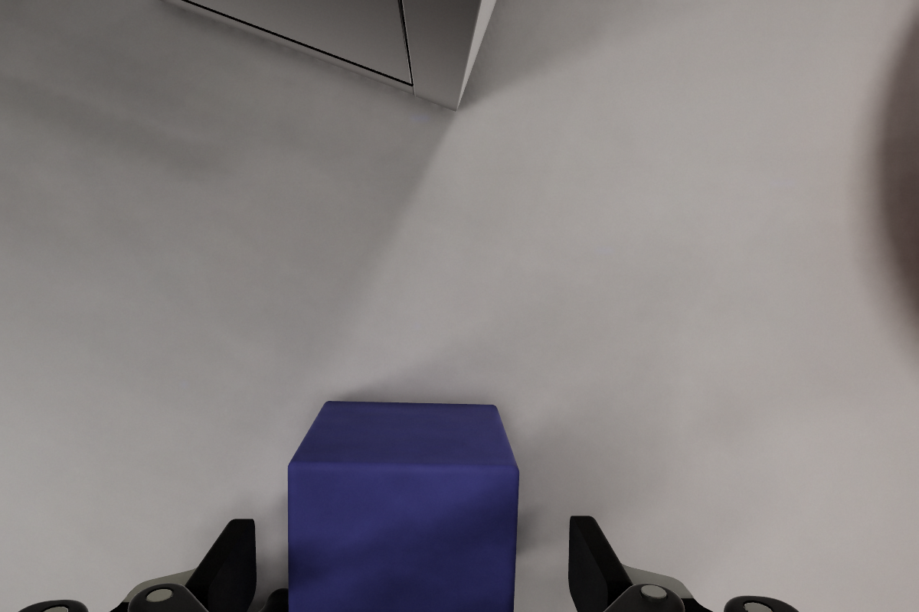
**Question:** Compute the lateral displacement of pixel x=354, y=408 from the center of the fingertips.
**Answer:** left 0.8 inches

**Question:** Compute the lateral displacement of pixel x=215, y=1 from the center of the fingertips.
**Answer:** left 2.1 inches

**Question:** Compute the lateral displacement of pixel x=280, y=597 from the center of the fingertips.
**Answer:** left 1.8 inches

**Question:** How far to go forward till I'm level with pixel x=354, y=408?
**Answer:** about 1.1 inches

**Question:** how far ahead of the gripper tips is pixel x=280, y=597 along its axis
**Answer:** about 1.1 inches

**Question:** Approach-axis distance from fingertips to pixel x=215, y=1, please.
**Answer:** about 0.2 inches

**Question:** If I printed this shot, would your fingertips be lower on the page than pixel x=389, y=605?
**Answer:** no

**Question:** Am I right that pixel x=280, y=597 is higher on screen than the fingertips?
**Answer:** no

